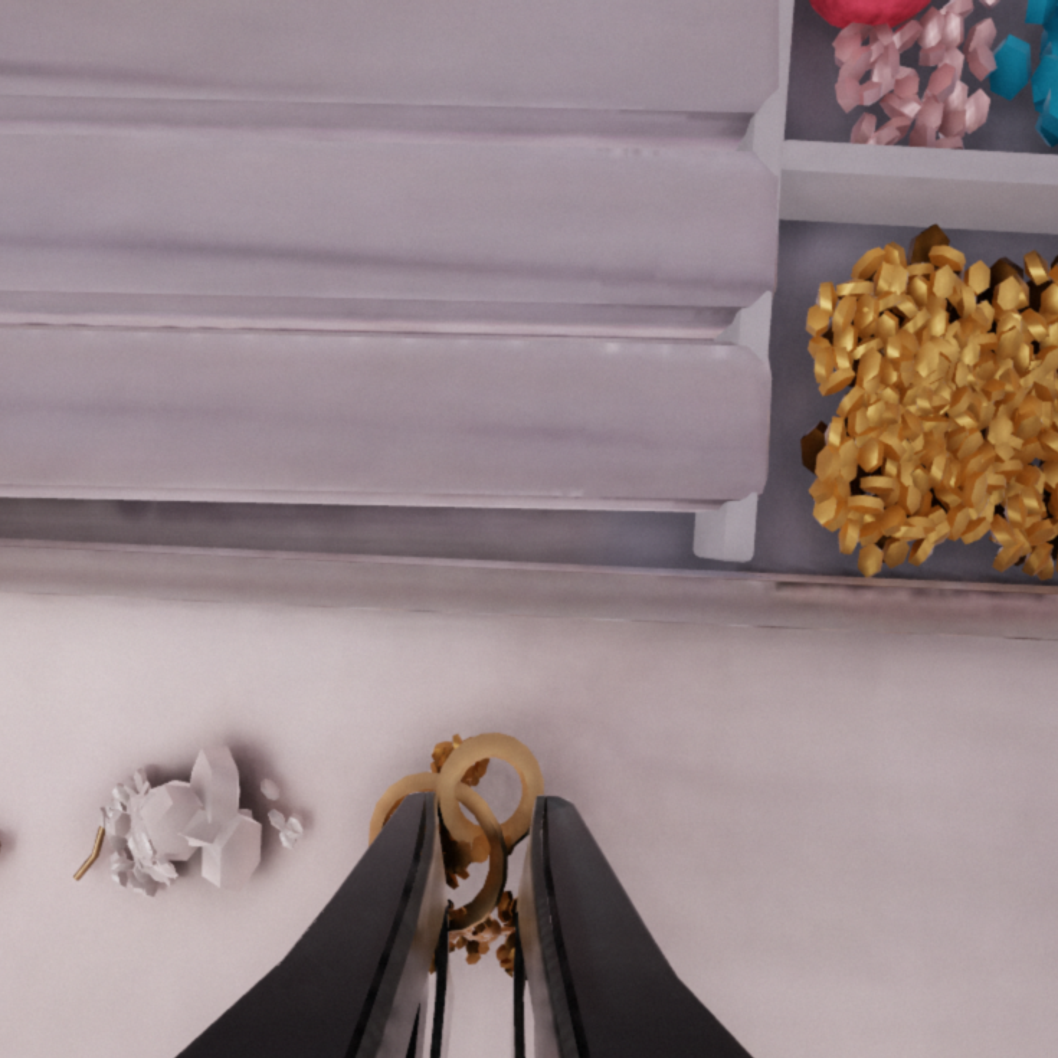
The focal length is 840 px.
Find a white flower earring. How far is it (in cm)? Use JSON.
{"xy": [159, 829], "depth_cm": 11.0}
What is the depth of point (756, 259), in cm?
9.6
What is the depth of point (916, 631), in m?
0.090
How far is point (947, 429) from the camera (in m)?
0.101
